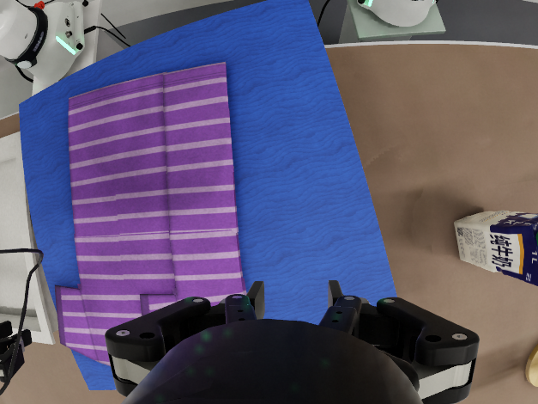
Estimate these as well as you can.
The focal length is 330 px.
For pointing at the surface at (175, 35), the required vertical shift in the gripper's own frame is up.
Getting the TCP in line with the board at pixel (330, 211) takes 3.5 centimeters right and 3.8 centimeters up.
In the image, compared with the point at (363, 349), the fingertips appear higher.
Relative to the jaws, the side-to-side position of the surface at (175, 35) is 17.7 centimeters left.
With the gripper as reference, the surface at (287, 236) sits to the left.
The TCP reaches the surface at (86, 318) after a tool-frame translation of 31.6 centimeters left, 12.5 centimeters down and 18.4 centimeters forward.
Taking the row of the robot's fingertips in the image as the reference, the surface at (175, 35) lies above it.
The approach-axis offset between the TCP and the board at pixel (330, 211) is 20.1 centimeters.
